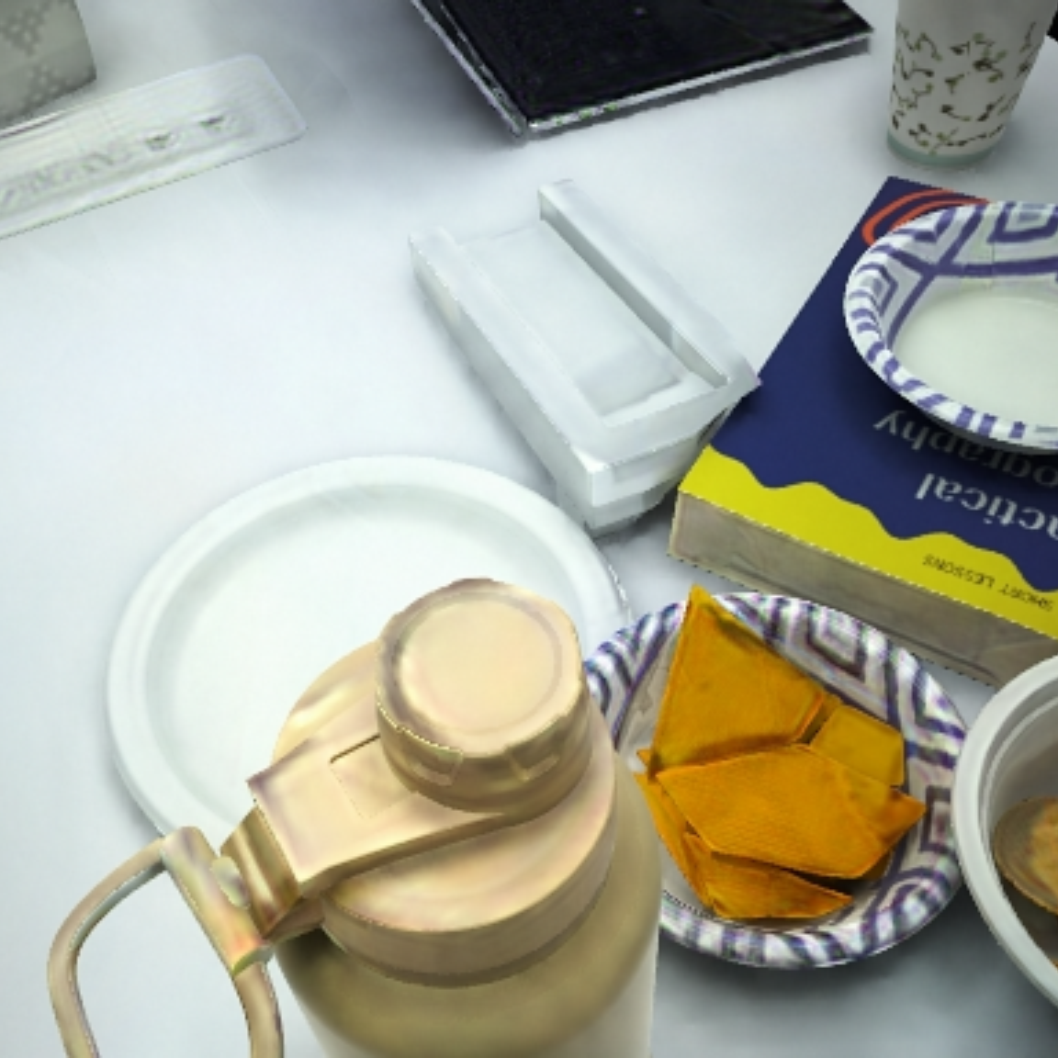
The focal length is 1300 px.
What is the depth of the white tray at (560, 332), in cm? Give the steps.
Real span: about 10.3 cm
Opposite edges: (495, 396), (674, 280)
Span in the image = sqrt((674 - 495)^2 + (396 - 280)^2) = 213 px
Depth = focal length * real span / span in the image = 1300 * 10.3 / 213 = 62.9 cm
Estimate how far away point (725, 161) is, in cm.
76.0
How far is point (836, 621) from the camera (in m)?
0.501
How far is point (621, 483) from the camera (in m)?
0.551
